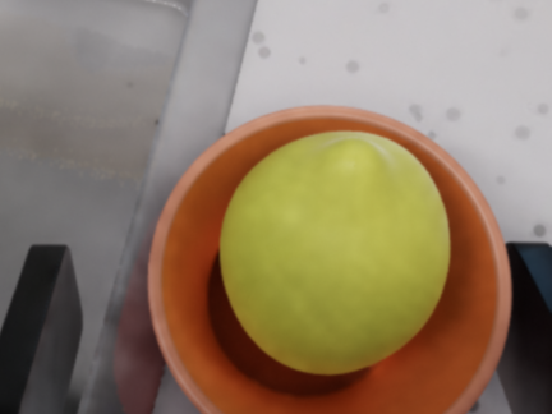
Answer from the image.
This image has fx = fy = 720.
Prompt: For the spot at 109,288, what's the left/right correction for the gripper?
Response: 1.8 inches to the left

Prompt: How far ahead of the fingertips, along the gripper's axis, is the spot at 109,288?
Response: 2.0 inches

